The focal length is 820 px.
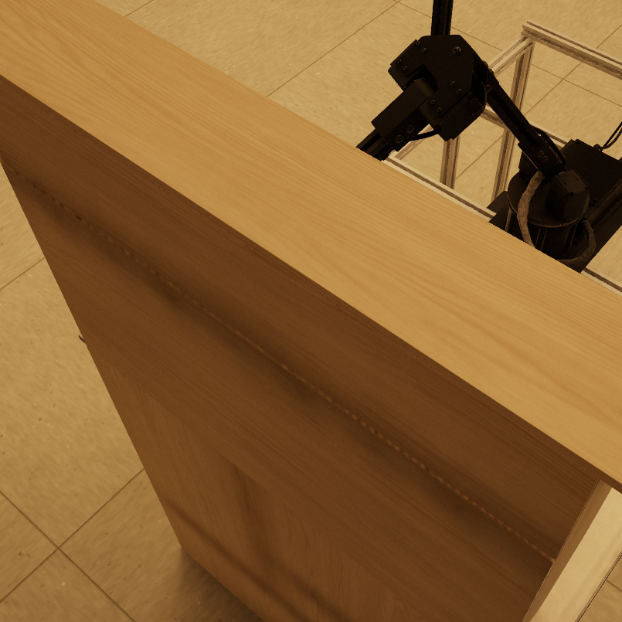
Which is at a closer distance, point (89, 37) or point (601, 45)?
point (89, 37)

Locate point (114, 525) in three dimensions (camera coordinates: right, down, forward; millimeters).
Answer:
(-379, 416, 1613)

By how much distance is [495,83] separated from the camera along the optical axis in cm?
79.8

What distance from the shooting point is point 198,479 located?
1099 millimetres

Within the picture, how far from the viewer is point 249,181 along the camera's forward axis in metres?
0.579

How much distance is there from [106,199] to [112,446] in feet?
3.706

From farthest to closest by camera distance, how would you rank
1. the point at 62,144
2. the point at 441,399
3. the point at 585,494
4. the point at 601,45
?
the point at 601,45, the point at 62,144, the point at 441,399, the point at 585,494

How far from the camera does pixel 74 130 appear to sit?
2.072ft

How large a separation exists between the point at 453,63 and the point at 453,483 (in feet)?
1.311

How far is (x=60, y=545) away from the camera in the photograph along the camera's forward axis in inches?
62.78

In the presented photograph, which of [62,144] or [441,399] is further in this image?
[62,144]

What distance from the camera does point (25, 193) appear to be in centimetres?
80.7

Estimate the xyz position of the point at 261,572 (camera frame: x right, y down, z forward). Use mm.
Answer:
(-73, 387, 1216)

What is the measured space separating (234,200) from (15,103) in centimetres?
23.3

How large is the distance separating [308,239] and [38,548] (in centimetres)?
127.2

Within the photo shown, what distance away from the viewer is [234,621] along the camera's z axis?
1.488 meters

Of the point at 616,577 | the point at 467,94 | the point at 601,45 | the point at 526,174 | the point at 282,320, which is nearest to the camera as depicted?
the point at 282,320

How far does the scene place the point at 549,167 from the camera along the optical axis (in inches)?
36.89

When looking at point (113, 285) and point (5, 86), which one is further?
point (113, 285)

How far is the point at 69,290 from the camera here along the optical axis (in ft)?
3.033

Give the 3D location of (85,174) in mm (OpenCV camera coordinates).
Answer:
(-180, -109, 675)

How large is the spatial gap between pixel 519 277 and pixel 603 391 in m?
0.093

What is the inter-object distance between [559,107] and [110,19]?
1845 mm
